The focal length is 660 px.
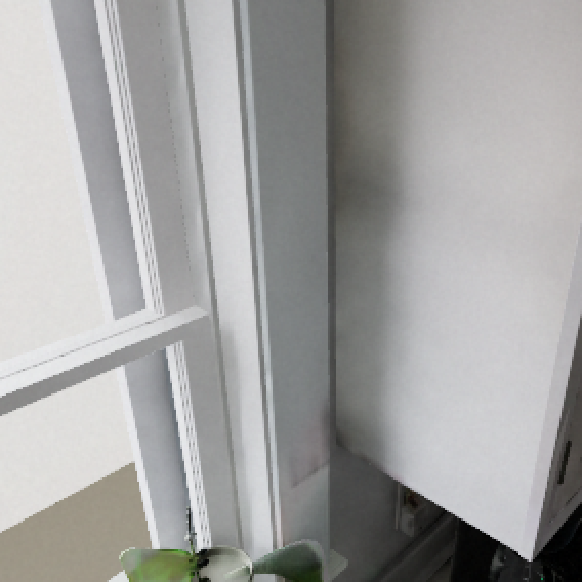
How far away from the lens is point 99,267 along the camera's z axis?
0.833 meters

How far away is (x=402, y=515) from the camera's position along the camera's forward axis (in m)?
1.159

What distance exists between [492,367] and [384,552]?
635 millimetres

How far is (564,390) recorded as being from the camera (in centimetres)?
63.0

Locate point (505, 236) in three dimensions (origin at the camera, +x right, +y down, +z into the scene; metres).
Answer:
(0.216, -0.053, 0.636)

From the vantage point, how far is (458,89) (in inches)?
24.77

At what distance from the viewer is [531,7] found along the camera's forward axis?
0.551 meters

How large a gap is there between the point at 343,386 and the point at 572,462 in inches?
12.75

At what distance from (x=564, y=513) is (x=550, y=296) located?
33.8 centimetres

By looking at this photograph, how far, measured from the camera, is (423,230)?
714 millimetres

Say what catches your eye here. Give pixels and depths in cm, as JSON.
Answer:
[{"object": "potted plant", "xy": [218, 580], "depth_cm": 88.8}]

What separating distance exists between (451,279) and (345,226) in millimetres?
161

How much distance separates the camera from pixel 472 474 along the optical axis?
2.529 ft

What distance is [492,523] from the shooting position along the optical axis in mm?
770

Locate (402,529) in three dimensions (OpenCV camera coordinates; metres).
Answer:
(0.212, 0.446, 1.173)
